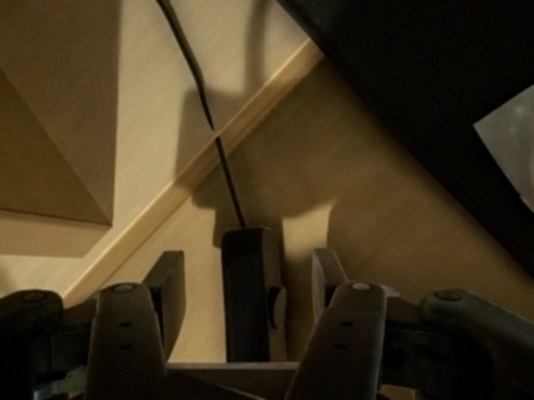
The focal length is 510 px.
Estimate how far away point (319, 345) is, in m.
0.083
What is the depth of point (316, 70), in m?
0.194
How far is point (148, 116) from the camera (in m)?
0.197
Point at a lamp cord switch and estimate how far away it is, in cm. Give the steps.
Location: (251, 318)
Opposite edges: (223, 296), (285, 293)
Size in the image = √((285 - 223)² + (296 - 293)²) = 62 px
Actual size ≈ 2.2 cm
Depth = focal length × actual size / size in the image = 510 × 2.2 / 62 = 18.1 cm
